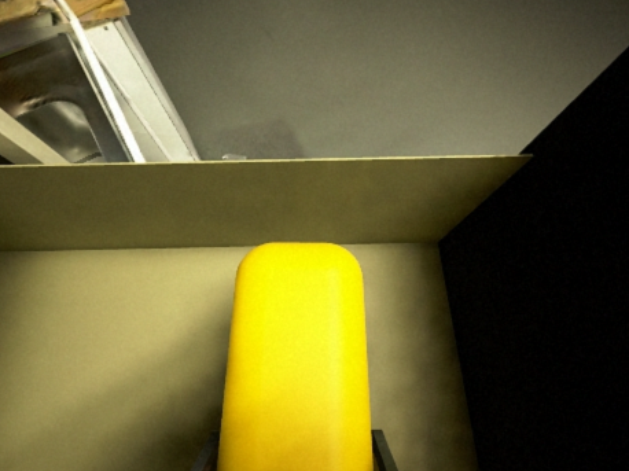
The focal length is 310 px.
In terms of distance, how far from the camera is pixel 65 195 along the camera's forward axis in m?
0.24

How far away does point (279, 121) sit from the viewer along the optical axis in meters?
1.70

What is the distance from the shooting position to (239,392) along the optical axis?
118 millimetres

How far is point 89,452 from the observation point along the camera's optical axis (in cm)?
29.2

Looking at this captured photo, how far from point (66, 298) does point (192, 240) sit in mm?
152

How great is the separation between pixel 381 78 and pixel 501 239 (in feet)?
6.04

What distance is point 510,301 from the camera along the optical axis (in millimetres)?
236

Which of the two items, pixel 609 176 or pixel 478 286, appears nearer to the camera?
pixel 609 176

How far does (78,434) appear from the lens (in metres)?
0.30

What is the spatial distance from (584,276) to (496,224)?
84 millimetres

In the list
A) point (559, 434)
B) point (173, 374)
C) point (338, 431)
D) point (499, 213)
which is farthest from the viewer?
point (173, 374)

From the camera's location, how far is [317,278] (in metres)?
0.13

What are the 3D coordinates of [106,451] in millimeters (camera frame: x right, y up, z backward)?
(-193, -200, -292)

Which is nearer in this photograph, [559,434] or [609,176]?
[609,176]

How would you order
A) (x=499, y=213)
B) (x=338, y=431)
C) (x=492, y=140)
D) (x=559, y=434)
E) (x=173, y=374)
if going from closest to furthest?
(x=338, y=431) → (x=559, y=434) → (x=499, y=213) → (x=173, y=374) → (x=492, y=140)

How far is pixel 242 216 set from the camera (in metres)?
0.28

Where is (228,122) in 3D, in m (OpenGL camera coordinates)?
(-0.472, 0.621, -1.697)

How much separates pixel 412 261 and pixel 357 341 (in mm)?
250

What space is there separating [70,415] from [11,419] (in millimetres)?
56

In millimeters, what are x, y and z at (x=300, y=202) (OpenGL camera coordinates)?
(-12, 28, -261)

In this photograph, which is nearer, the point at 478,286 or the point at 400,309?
the point at 478,286

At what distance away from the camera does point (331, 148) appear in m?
1.64

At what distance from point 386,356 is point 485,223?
0.532 ft
